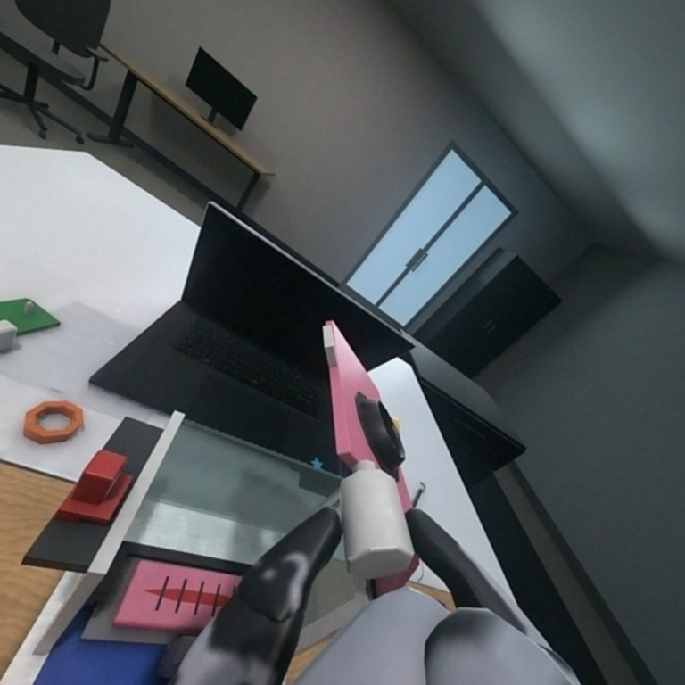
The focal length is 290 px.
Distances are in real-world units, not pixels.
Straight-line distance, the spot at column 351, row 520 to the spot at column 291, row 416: 42.7 cm.
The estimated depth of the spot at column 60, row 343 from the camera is 35.7 cm.
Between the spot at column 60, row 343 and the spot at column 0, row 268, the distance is 14.3 cm.
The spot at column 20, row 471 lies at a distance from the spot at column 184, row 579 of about 17.4 cm.
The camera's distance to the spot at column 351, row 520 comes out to 9.0 cm.
